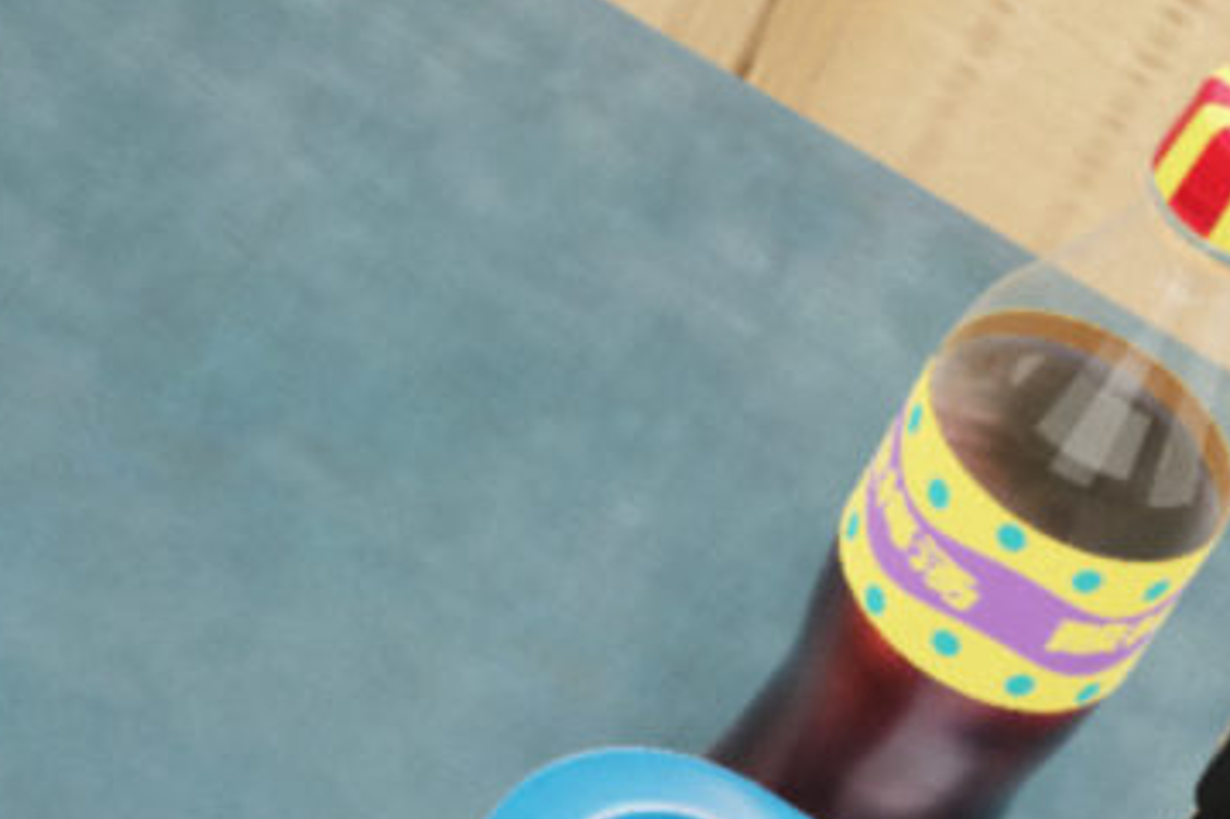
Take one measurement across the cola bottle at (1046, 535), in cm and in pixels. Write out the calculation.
Actual span: about 6.2 cm
Edges: (884, 439), (1171, 609)
Span in pixels = sqrt((1171 - 884)^2 + (609 - 439)^2) = 334 px
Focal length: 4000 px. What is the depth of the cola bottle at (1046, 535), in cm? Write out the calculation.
Depth = focal length * actual span / span in pixels = 4000 * 6.2 / 334 = 74.3 cm
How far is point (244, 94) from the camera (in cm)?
95.3
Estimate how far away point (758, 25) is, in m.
1.705
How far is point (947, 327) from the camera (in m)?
1.007
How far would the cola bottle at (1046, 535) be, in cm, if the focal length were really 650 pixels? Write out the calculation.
Depth = focal length * actual span / span in pixels = 650 * 6.2 / 334 = 12.1 cm
